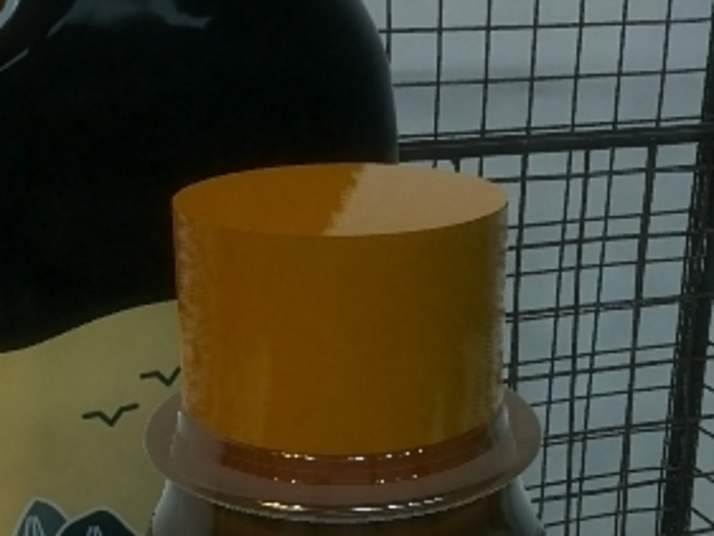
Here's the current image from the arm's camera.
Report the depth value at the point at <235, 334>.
That's 84 millimeters.
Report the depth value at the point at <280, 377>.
That's 83 millimeters.
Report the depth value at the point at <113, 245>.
That's 134 millimeters.
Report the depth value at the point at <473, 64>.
That's 363 millimeters.
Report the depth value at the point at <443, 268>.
That's 82 millimeters.
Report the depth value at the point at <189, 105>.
That's 133 millimeters.
